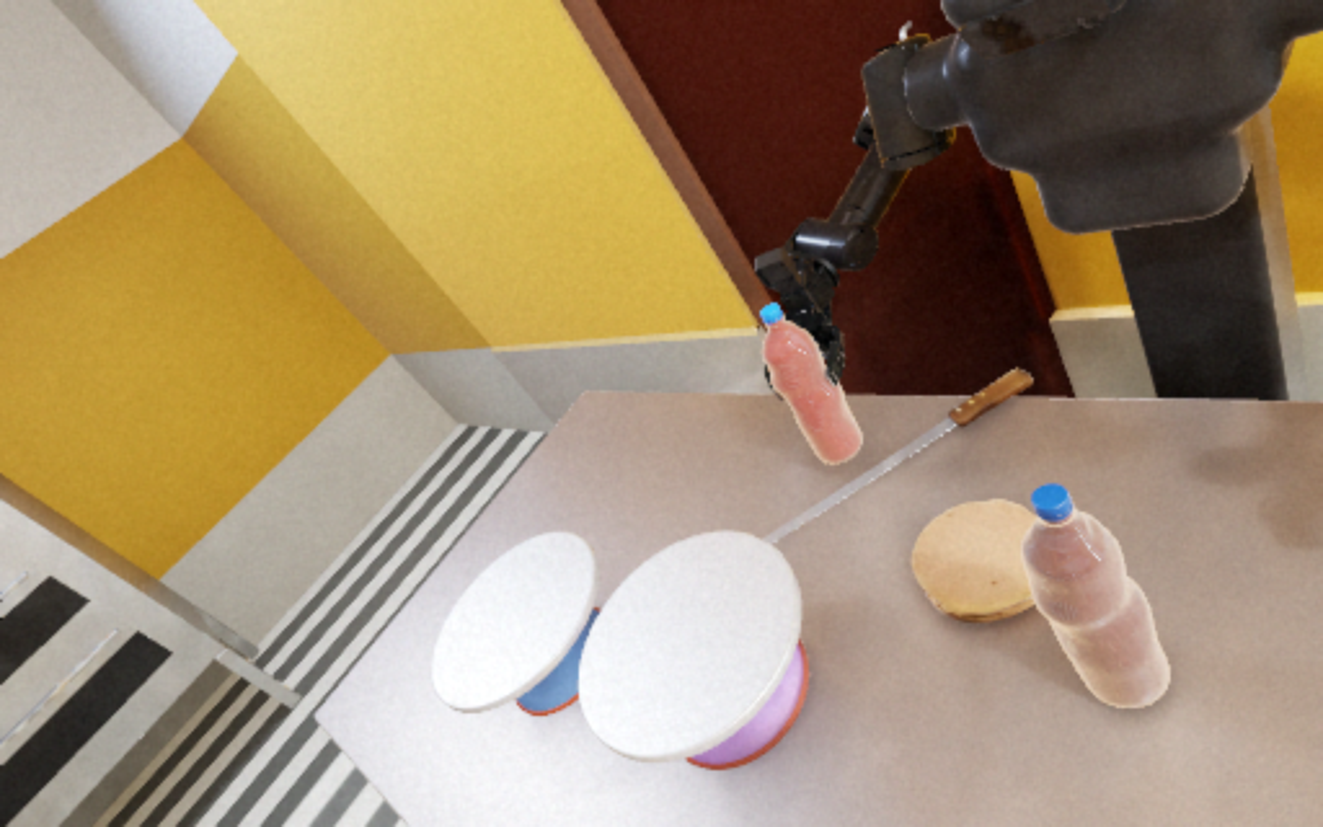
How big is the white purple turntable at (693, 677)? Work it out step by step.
Physical size ≈ 28.6 cm
Endpoints: (693, 535), (693, 764)
Size in the image = 764 − 535 = 229 px
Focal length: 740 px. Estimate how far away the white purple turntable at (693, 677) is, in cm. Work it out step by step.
Distance from the camera = focal length × physical size / size in the image = 740 × 28.6 / 229 = 92.4 cm
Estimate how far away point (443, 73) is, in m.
2.189
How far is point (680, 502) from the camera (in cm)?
132.5
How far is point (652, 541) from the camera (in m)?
1.290
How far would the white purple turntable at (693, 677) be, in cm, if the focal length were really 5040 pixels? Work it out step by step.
Distance from the camera = focal length × physical size / size in the image = 5040 × 28.6 / 229 = 629.4 cm
